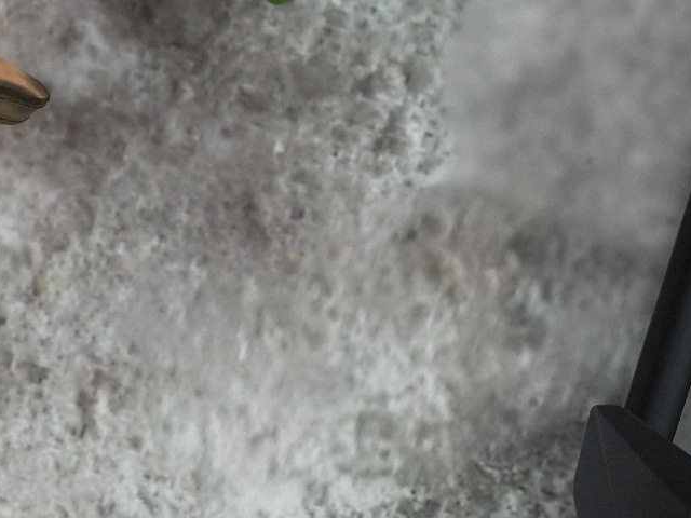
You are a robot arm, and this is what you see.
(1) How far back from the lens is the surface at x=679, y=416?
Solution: 597 mm
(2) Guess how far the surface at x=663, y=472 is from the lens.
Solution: 74 mm
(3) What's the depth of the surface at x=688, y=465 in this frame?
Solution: 75 mm
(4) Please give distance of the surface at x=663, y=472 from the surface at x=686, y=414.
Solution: 538 mm
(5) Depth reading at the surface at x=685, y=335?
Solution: 596 mm
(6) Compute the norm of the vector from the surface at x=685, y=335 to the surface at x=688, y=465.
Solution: 564 mm
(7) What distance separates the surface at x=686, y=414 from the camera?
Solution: 564 mm
